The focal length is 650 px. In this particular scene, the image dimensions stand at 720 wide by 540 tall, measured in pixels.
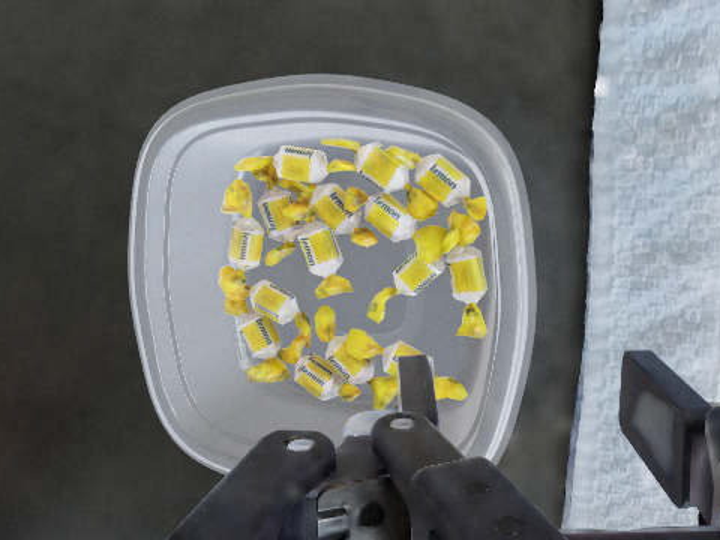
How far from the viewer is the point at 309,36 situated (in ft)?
0.969

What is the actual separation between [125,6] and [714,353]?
31.4 centimetres

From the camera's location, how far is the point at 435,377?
0.981 feet

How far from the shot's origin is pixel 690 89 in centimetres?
24.1

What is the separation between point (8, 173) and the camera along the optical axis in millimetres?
372

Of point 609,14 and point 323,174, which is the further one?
point 323,174

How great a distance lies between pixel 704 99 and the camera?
24.1cm

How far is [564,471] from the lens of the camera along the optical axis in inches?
11.69

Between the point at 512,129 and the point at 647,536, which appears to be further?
the point at 512,129

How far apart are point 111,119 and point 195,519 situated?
0.292m

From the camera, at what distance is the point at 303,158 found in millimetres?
293

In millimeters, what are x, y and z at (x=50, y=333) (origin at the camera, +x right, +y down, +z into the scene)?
(-178, 37, 386)

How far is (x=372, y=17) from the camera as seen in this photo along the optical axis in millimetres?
284

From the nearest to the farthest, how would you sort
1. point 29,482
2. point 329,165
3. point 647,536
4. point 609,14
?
point 647,536 → point 609,14 → point 329,165 → point 29,482

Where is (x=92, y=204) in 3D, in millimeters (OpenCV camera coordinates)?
(-143, -35, 357)

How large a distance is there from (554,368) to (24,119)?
0.303 m

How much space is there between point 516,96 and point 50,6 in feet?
0.790
